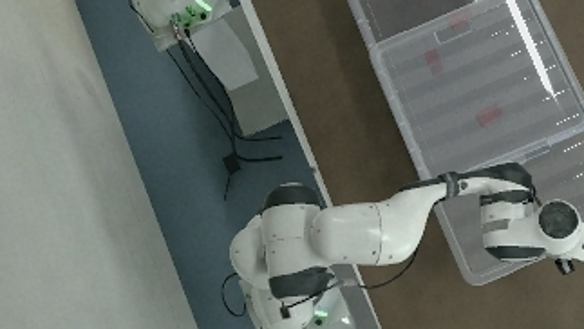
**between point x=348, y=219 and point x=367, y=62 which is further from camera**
Point x=367, y=62

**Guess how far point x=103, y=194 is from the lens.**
10.1 ft

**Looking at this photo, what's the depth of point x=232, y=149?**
11.0 ft

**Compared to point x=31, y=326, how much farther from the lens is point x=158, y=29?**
2.4 ft

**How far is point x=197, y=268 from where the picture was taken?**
11.3 ft

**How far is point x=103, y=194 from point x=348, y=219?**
4.1 ft

